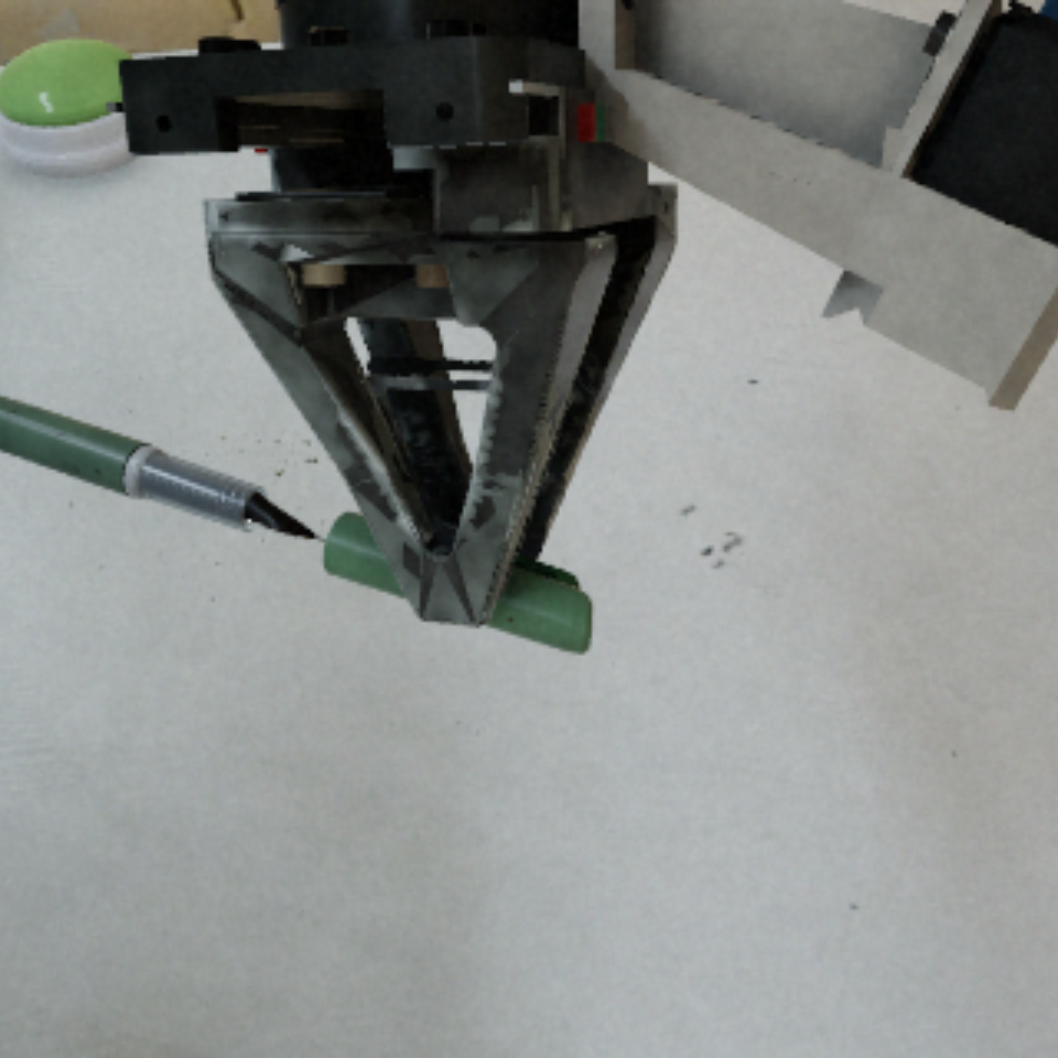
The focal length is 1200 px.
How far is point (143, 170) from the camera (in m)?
0.62
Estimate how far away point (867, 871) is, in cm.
36.5
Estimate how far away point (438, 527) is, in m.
0.23
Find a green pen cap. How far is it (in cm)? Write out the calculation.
Pixel: (550, 603)
Edges: (502, 590), (591, 620)
Size in the image = sqrt((591 - 502)**2 + (620 - 590)**2) = 94 px
Physical size ~ 1.8 cm
Distance from the camera = focal length * physical size / size in the image = 1200 * 1.8 / 94 = 23.0 cm
